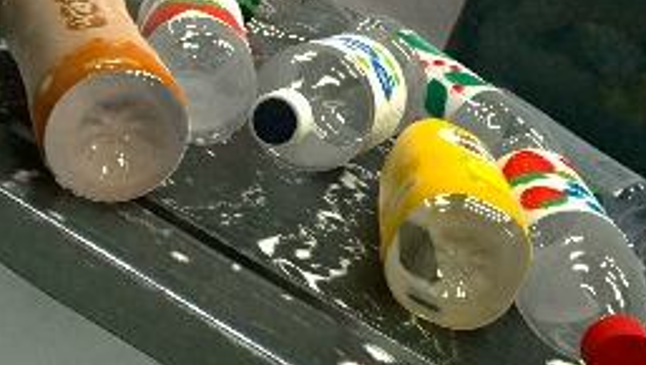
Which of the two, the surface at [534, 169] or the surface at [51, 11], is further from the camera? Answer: the surface at [534, 169]
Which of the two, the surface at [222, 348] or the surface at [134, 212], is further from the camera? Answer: the surface at [134, 212]
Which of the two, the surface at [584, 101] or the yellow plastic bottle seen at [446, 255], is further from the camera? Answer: the surface at [584, 101]
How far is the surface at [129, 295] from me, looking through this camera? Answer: 19 inches
